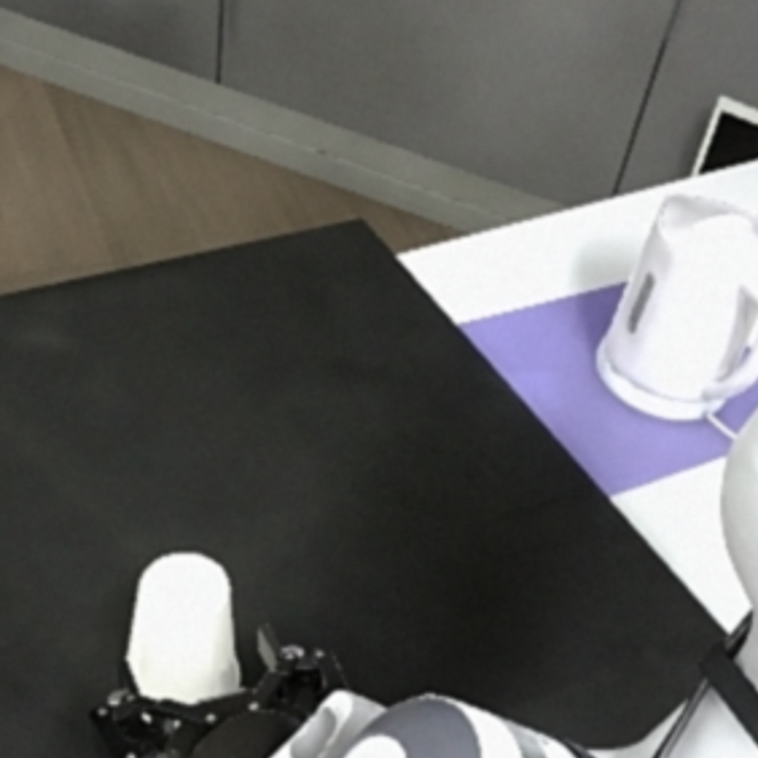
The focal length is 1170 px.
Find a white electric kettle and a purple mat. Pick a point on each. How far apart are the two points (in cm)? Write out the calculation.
White electric kettle: pixel (673, 345), depth ≈ 110.8 cm
Purple mat: pixel (624, 436), depth ≈ 113.8 cm
Gap across the image ≈ 9.5 cm
Depth gap = 113.8 - 110.8 = 3.0 cm
Total distance = √(gap across the image² + depth gap²) = √(9.5² + 3.0²) = 10.0 cm
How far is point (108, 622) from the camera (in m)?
0.89
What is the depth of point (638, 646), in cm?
94.5
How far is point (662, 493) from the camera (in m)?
1.09
